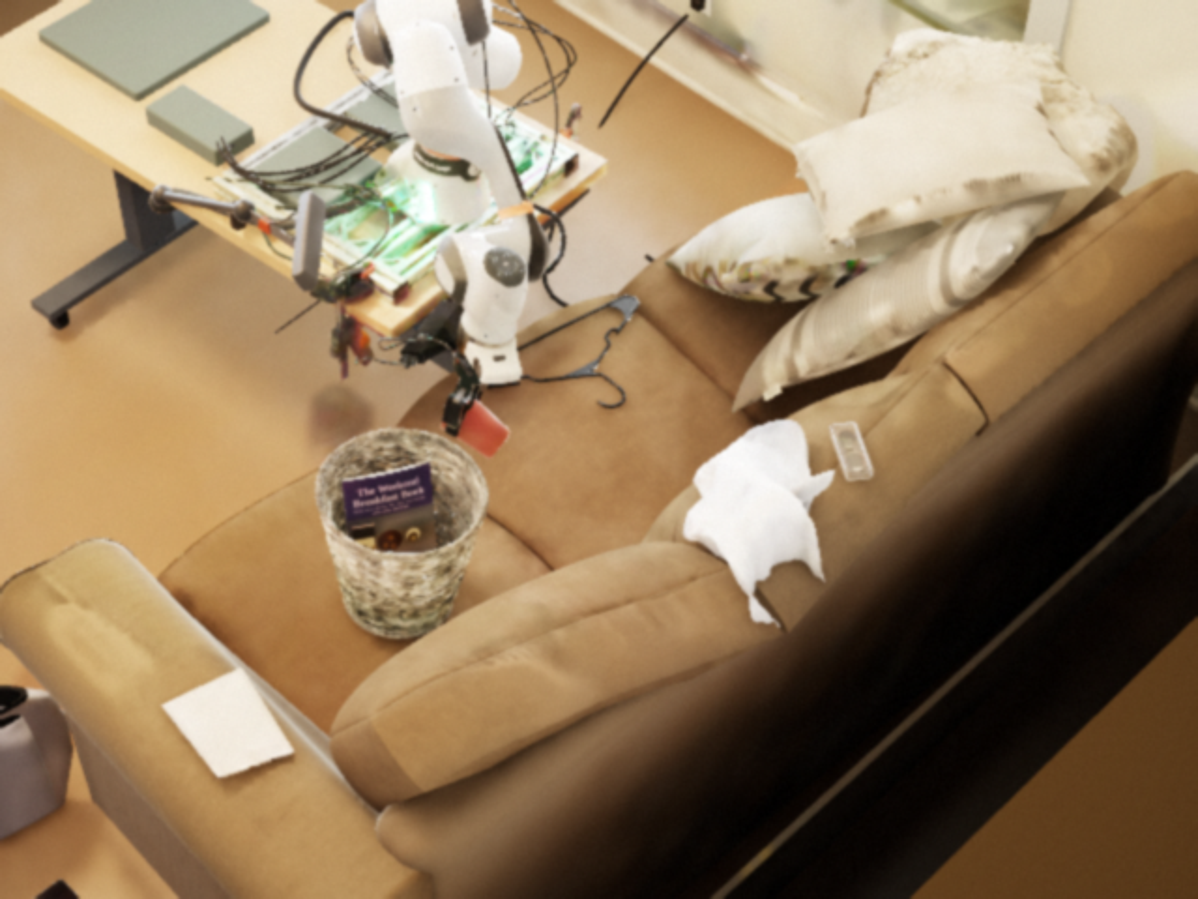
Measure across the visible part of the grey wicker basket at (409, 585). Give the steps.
Actual size: about 26.6 cm
Edges: (329, 551), (486, 508)
Size in pixels = sqrt((486 - 329)^2 + (551 - 508)^2) = 163 px
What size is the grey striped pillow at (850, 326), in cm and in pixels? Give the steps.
Actual size: about 68.4 cm
Edges: (735, 395), (1061, 202)
Size in pixels = sqrt((1061 - 735)^2 + (395 - 202)^2) = 379 px
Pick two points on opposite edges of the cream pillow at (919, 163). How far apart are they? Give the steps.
Actual size: about 44.7 cm
Edges: (810, 192), (1051, 129)
Size in pixels = sqrt((1051 - 810)^2 + (192 - 129)^2) = 249 px
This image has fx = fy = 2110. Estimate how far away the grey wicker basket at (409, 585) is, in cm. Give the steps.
Distance from the camera = focal length * actual size / size in pixels = 2110 * 26.6 / 163 = 344.3 cm
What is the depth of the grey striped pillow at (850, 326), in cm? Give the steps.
Distance from the camera = focal length * actual size / size in pixels = 2110 * 68.4 / 379 = 380.8 cm
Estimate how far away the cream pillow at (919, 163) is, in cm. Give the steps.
Distance from the camera = focal length * actual size / size in pixels = 2110 * 44.7 / 249 = 378.8 cm
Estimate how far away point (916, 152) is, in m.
3.764
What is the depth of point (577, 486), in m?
3.826
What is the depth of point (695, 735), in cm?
333.8
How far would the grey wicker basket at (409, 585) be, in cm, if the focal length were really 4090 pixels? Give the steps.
Distance from the camera = focal length * actual size / size in pixels = 4090 * 26.6 / 163 = 667.4 cm
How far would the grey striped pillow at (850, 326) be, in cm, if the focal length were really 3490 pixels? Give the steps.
Distance from the camera = focal length * actual size / size in pixels = 3490 * 68.4 / 379 = 629.9 cm
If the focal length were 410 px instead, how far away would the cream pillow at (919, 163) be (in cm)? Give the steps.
Distance from the camera = focal length * actual size / size in pixels = 410 * 44.7 / 249 = 73.6 cm
